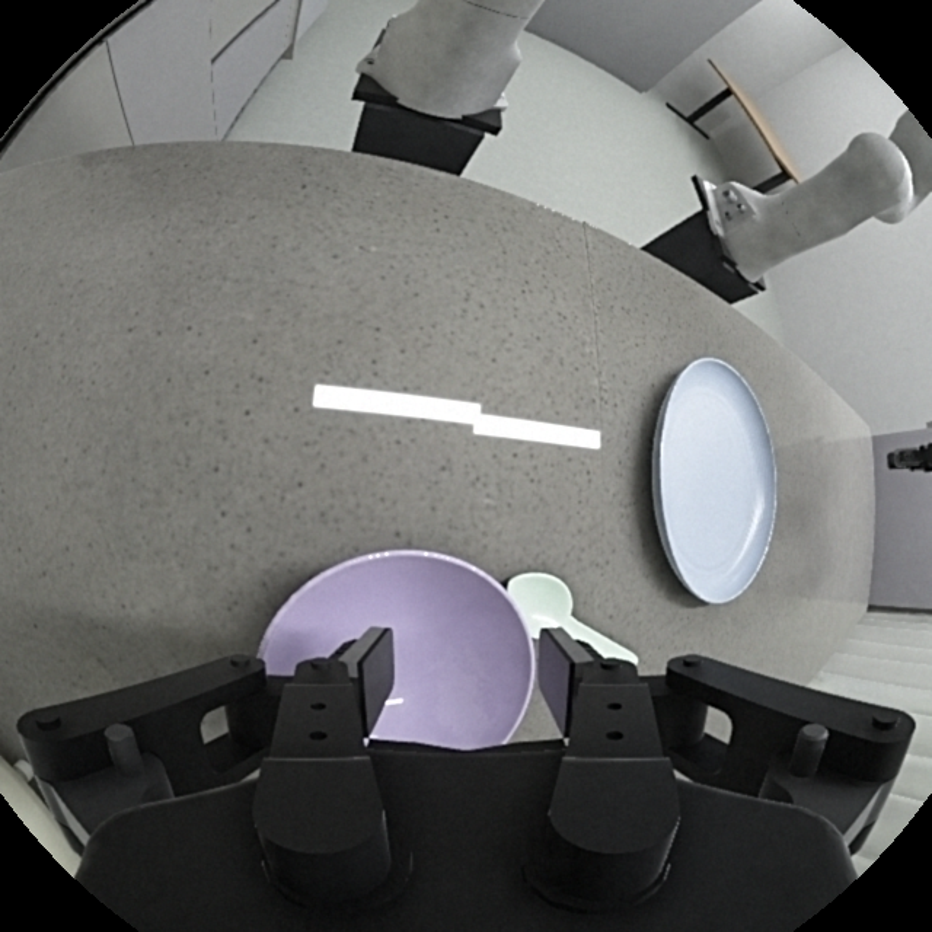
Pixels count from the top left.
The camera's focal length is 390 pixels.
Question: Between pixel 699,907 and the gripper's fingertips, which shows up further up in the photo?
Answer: the gripper's fingertips

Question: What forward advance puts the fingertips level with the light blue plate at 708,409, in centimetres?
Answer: ~20.5 centimetres

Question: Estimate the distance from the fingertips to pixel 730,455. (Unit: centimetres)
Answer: ~37.2 centimetres

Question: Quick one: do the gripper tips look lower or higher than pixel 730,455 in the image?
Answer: lower

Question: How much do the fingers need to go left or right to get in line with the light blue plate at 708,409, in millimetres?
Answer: 242 millimetres right

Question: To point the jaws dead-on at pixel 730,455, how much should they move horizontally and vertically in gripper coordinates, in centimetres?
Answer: 27.9 centimetres right / 10.4 centimetres up

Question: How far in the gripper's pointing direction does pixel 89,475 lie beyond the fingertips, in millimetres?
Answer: ~26 millimetres

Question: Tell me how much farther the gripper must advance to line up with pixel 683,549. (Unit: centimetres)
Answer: ~19.2 centimetres

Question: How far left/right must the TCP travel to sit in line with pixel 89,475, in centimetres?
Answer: 21.2 centimetres left

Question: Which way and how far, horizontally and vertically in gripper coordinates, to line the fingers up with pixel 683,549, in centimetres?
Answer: 19.3 centimetres right / 1.4 centimetres up

